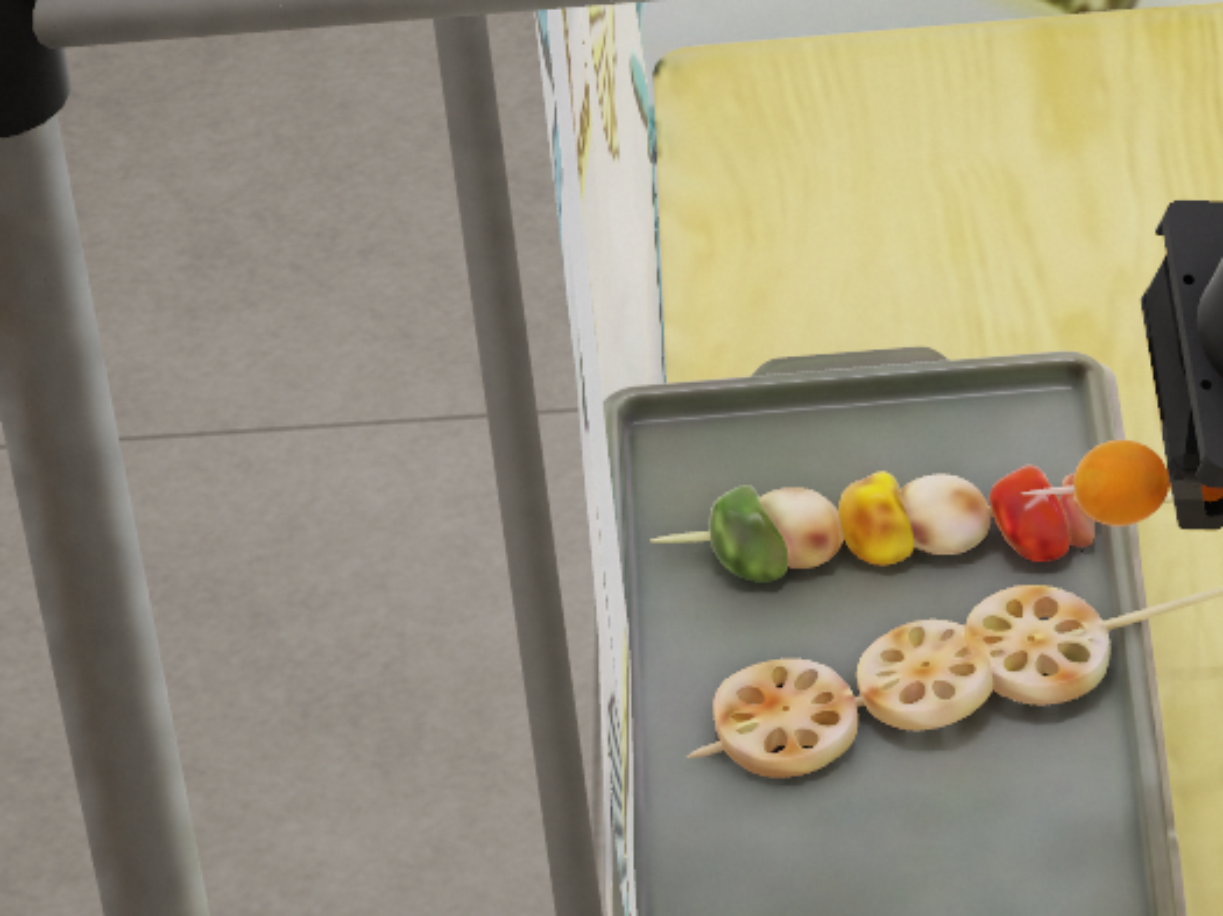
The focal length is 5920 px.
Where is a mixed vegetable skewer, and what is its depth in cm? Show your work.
Location: (767, 553)
Edges: (868, 478), (874, 563)
Size in pixels = sqrt((874 - 868)^2 + (563 - 478)^2) = 85 px
Real size: about 3.2 cm
Depth = focal length * real size / size in pixels = 5920 * 3.2 / 85 = 222.9 cm
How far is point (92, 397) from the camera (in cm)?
124.2
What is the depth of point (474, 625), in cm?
340.2
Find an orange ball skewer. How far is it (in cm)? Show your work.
Location: (1135, 478)
Edges: (1082, 459), (1124, 526)
Size in pixels = sqrt((1124 - 1082)^2 + (526 - 459)^2) = 79 px
Real size: about 2.7 cm
Depth = focal length * real size / size in pixels = 5920 * 2.7 / 79 = 202.3 cm
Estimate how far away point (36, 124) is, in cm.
118.9
